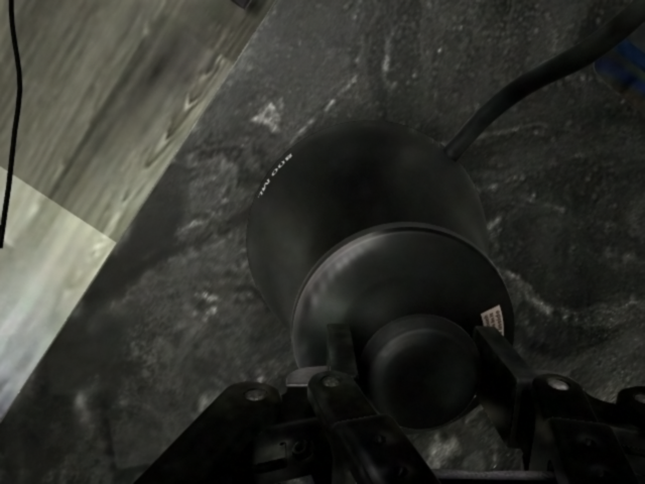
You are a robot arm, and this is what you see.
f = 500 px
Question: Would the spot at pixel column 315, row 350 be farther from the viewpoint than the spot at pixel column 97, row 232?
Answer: no

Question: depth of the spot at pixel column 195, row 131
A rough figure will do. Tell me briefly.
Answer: I'd estimate 32 cm.

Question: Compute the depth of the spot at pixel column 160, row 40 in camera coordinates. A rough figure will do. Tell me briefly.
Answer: Close to 111 cm.

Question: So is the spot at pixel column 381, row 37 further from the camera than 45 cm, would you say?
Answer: no

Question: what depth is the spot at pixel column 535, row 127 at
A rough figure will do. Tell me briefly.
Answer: Its depth is about 32 cm.

